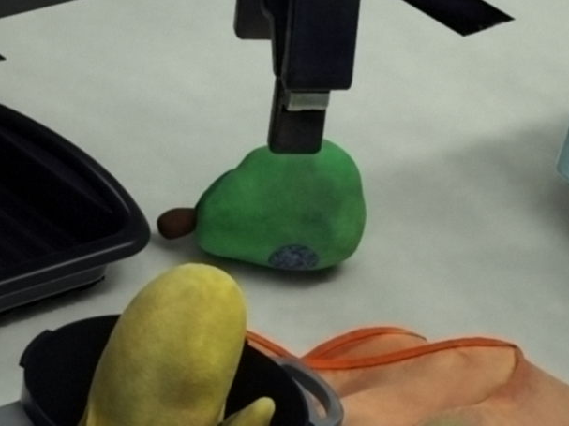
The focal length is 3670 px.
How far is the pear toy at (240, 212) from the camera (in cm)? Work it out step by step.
True span ≈ 9.7 cm
Endpoints: (156, 222), (364, 199)
Apparent span = √((364 - 156)² + (222 - 199)²) = 209 px
Depth = focal length · true span / apparent span = 3670 · 9.7 / 209 = 170.3 cm
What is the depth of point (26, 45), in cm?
185.8
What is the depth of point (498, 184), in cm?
185.9
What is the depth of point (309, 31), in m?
1.44
